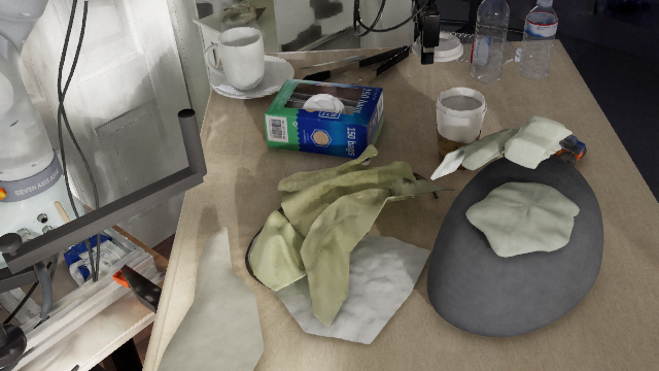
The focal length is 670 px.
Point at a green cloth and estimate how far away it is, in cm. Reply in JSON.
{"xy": [341, 201], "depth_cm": 101.0}
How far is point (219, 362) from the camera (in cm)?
86.2
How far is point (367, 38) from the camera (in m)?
1.933
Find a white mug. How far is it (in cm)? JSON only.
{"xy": [241, 47], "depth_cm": 133.6}
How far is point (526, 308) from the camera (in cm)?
85.3
